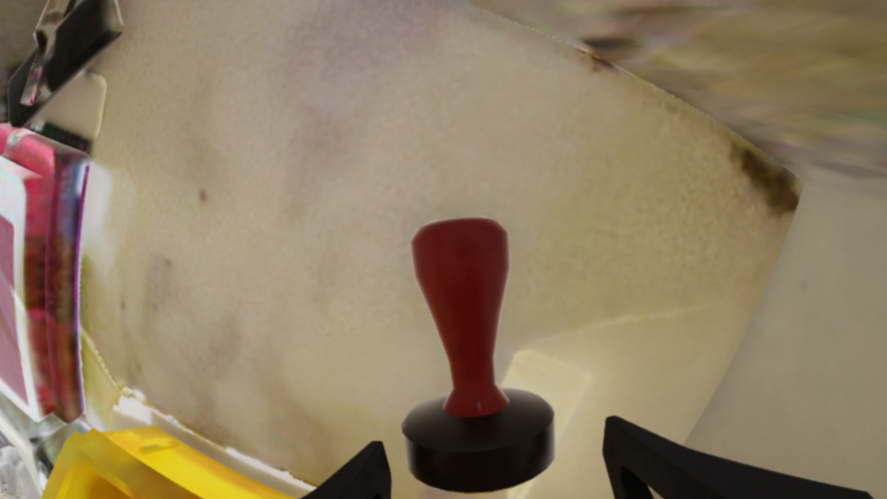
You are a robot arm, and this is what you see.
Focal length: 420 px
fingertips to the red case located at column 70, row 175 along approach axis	3.5 centimeters
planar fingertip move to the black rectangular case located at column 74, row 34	16.6 centimeters to the left, 14.1 centimeters up
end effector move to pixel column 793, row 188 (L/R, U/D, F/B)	11.1 centimeters to the right, 7.1 centimeters up, 2.9 centimeters forward
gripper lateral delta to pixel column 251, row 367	8.7 centimeters to the left
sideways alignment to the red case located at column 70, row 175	16.5 centimeters to the left
